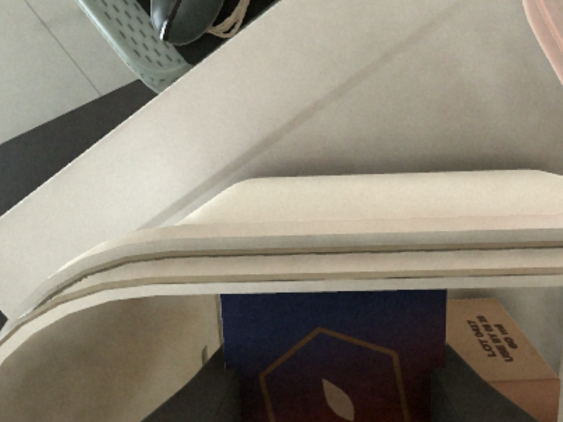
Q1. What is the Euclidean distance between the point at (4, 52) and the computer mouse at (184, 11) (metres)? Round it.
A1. 1.00 m or so.

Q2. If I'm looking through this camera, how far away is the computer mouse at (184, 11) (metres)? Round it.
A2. Roughly 0.43 m.

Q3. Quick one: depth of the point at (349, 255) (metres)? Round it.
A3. Somewhere near 0.07 m.

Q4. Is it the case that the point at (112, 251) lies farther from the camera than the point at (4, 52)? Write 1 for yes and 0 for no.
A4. 0

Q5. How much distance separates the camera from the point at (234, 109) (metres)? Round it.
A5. 0.18 m or so.

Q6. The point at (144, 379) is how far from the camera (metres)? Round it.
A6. Approximately 0.14 m.

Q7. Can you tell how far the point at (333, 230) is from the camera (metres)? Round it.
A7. Maybe 0.07 m.

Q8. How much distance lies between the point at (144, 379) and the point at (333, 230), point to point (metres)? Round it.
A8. Straight line: 0.09 m.

